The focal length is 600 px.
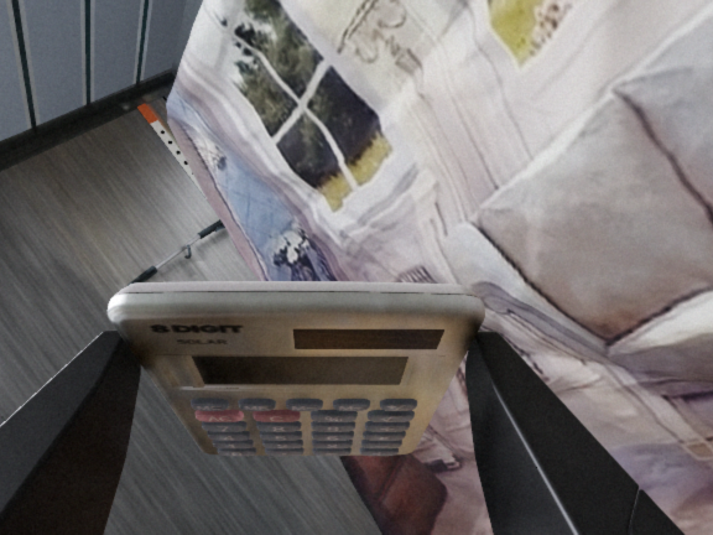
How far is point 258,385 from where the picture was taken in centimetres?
11.5

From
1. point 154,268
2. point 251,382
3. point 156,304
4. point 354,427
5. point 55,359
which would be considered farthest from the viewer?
point 154,268

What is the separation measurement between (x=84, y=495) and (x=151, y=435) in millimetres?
1911

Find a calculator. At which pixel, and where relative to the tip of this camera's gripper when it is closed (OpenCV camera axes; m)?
[246, 367], offset (-0.008, 0.003, 0.003)

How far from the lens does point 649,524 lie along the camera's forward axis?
0.221ft

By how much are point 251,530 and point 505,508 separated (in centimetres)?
195.8

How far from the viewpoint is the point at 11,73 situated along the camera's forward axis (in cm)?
170.4

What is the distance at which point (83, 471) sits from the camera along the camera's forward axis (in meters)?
0.083

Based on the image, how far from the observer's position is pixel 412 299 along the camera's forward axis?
8.9cm

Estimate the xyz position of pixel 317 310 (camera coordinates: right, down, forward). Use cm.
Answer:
(-0.6, 0.6, 8.7)

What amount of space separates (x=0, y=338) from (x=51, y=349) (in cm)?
14.5

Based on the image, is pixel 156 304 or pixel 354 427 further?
pixel 354 427

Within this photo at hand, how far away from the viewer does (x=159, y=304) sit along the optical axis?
86 mm

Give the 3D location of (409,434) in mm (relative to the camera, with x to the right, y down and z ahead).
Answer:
(12, 40, 144)

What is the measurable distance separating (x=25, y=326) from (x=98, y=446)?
1.980 meters

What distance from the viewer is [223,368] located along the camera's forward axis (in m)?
0.107

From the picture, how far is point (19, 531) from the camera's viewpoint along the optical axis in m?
0.069

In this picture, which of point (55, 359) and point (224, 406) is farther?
point (55, 359)
